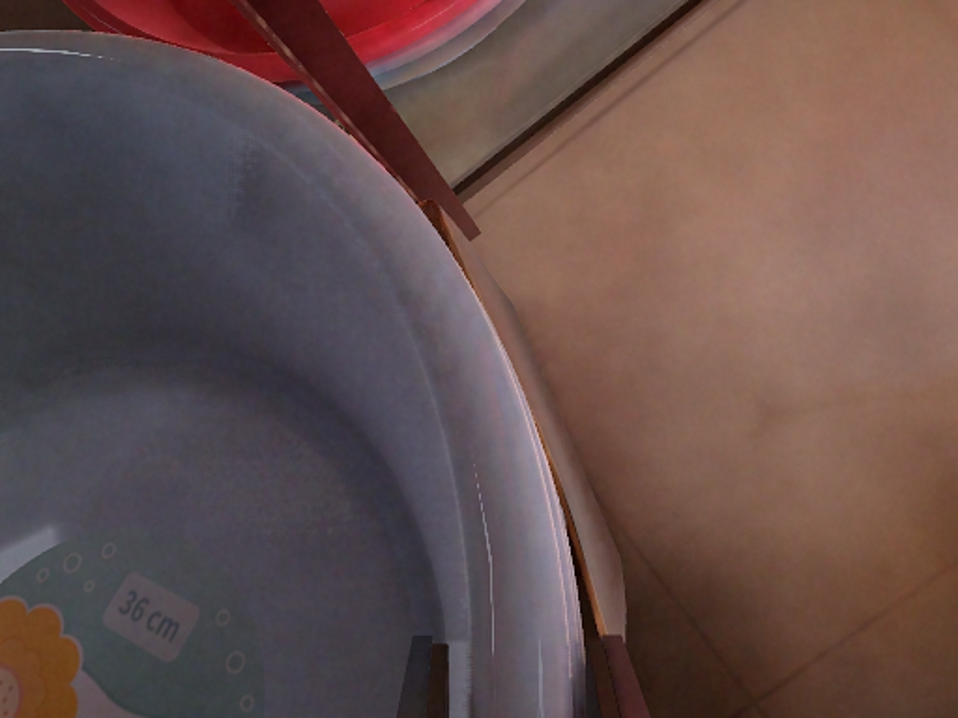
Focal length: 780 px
Centering the tool tip on the spot at pixel (287, 401) calls for a sideways translation of 3.2 inches left.
Relative to the camera, the spot at pixel (184, 386) sits at a depth of 12.3 inches.
Counting only the direction the gripper points, the spot at pixel (287, 401) is ahead of the jaw tips by 6.1 inches.
The spot at pixel (19, 640) is at a depth of 11.0 inches.
